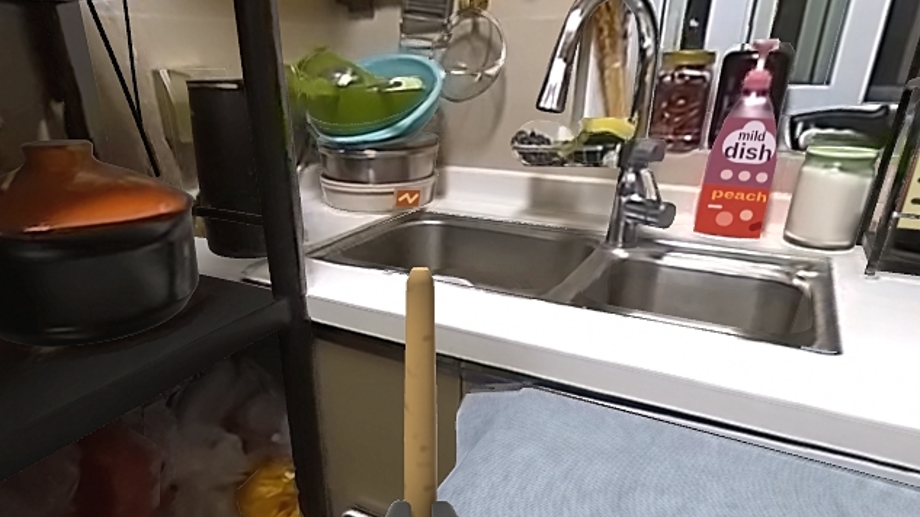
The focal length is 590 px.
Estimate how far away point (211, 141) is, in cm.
82.1
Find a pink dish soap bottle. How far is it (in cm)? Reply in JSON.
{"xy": [744, 156], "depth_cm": 90.6}
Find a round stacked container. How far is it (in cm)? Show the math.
Position in the image: (359, 186)
Edges: (318, 176), (437, 171)
Size in the image = √((437 − 318)² + (176 − 171)²) = 119 px
True size ≈ 23.6 cm
Depth = focal length × true size / size in the image = 590 × 23.6 / 119 = 117.0 cm
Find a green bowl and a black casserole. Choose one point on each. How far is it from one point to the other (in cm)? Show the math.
Green bowl: at (388, 102), depth ≈ 101.8 cm
Black casserole: at (122, 259), depth ≈ 57.6 cm
Offset in the image plane ≈ 40.3 cm
Depth offset = 101.8 − 57.6 = 44.2 cm
Distance = √(offset in the image plane² + depth offset²) = √(40.3² + 44.2²) = 59.8 cm
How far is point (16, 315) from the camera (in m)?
0.56
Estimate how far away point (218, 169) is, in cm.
83.3
